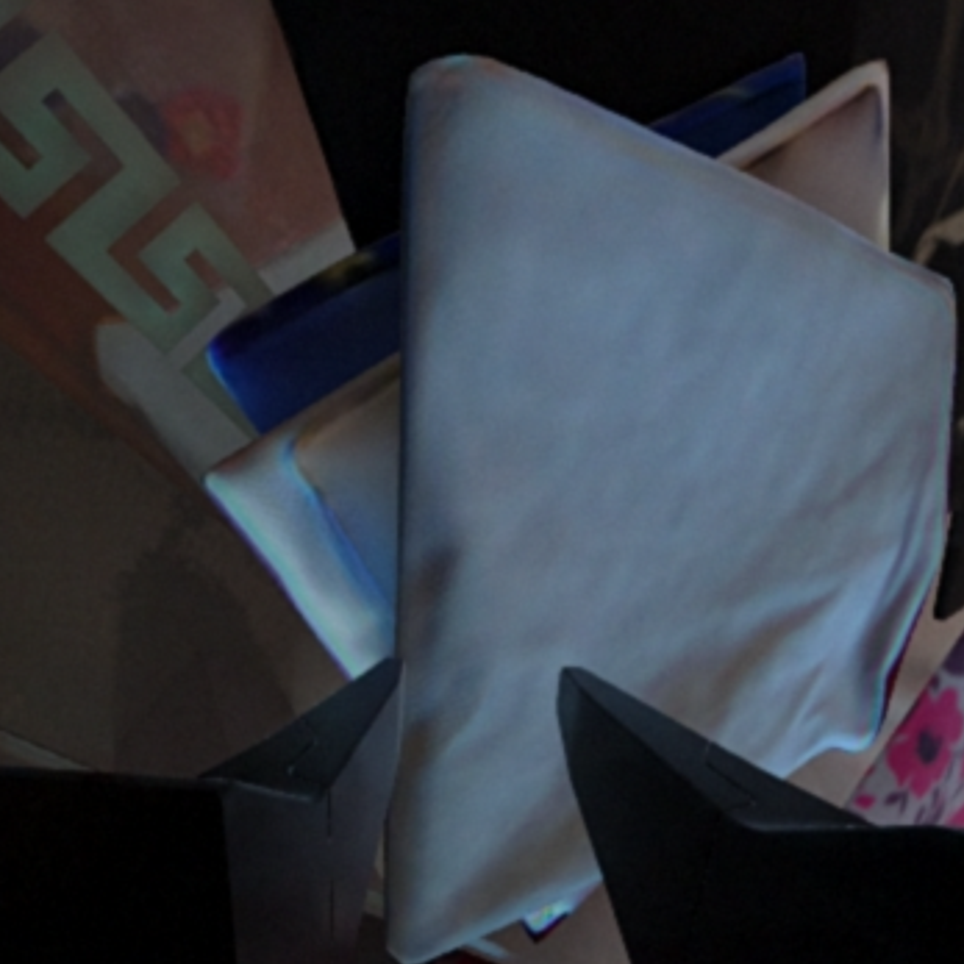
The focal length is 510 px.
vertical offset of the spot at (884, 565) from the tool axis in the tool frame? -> You'd move 0.5 inches down.
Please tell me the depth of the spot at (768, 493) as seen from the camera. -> It's roughly 7.1 inches from the lens.
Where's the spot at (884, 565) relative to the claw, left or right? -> Hmm, right.
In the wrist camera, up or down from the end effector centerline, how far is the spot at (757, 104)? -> Nudge it 6.2 inches up.
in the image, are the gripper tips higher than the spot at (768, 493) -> No.
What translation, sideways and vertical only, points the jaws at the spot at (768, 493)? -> It needs 4.1 inches right and 1.1 inches up.
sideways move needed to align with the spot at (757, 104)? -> From here, 3.8 inches right.
